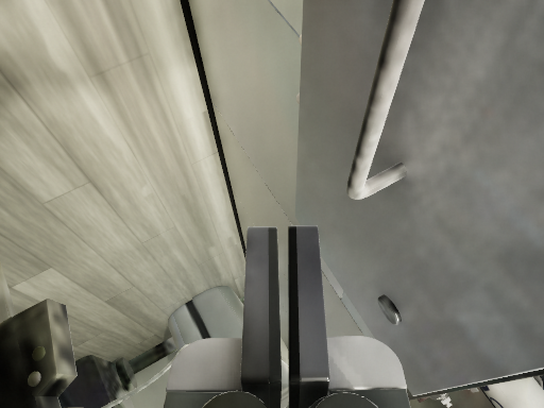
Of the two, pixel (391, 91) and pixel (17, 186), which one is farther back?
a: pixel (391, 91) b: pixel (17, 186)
b
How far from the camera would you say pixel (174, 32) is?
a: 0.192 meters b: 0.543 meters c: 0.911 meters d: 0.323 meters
c
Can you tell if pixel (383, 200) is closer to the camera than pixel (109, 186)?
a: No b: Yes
b
